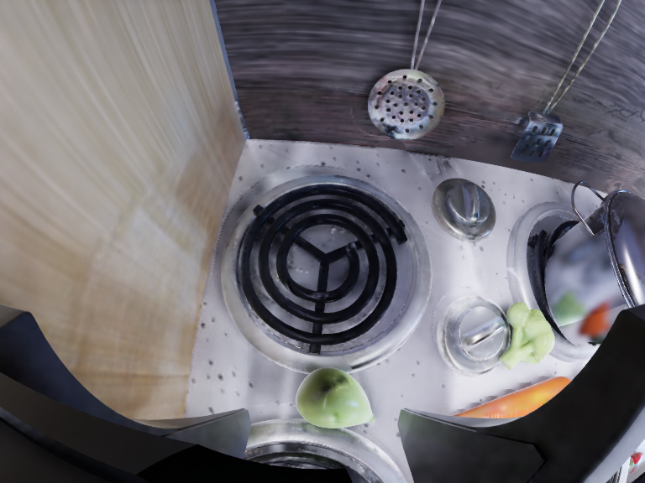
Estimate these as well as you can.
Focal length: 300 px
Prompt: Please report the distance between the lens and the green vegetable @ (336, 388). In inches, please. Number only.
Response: 5.2

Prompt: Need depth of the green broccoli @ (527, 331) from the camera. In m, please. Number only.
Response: 0.146

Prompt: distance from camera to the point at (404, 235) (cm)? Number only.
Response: 18.0

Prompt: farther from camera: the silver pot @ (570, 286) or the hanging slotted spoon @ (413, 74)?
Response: hanging slotted spoon

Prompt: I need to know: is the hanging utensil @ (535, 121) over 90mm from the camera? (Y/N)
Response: Y

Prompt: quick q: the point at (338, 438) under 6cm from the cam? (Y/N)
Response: N

